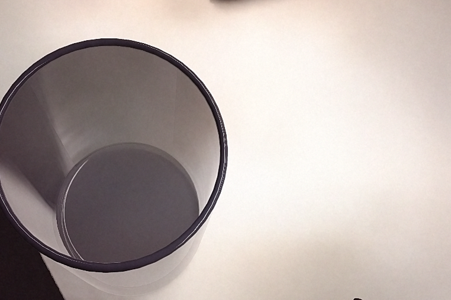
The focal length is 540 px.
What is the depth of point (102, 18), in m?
0.300
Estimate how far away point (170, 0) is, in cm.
30.7
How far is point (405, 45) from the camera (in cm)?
30.6
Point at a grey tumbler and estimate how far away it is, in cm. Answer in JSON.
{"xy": [138, 126], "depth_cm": 24.4}
